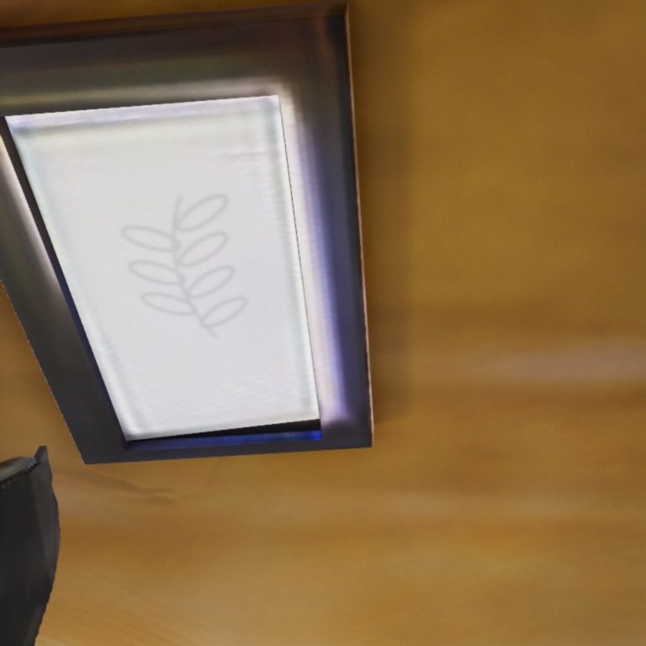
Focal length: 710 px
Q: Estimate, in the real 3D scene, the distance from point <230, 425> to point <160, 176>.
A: Approx. 9.8 cm.
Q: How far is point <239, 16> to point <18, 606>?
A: Approx. 14.3 cm.
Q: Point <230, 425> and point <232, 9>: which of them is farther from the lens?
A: Point <230, 425>.
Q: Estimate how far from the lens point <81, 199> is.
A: Approx. 19.9 cm.
